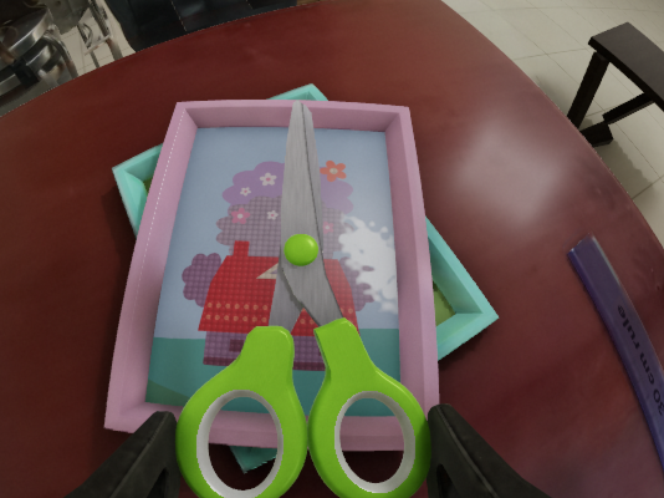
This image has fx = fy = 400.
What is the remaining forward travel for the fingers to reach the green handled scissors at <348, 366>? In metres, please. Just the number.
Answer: 0.009
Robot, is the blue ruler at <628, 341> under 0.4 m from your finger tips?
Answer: Yes
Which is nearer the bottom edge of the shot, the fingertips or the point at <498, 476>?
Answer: The point at <498, 476>
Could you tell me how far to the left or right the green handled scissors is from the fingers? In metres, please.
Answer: right 0.012
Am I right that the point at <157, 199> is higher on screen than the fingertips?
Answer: Yes
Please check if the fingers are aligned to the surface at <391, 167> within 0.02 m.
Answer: No
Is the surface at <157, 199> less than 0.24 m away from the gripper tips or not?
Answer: Yes
